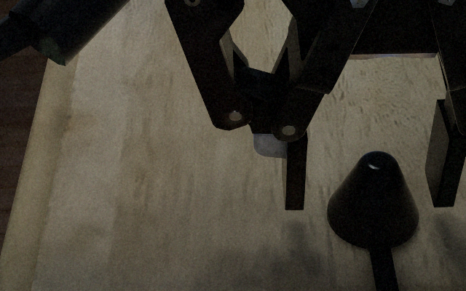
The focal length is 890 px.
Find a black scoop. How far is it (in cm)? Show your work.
Pixel: (386, 198)
Opposite edges: (351, 244), (414, 199)
Apparent size = sqrt((414 - 351)^2 + (244 - 199)^2) = 77 px
Physical size ≈ 3.0 cm
Distance from the camera = focal length * physical size / apparent size = 890 * 3.0 / 77 = 34.7 cm
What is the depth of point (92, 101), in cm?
40.7
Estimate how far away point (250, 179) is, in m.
0.368
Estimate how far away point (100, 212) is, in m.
0.356
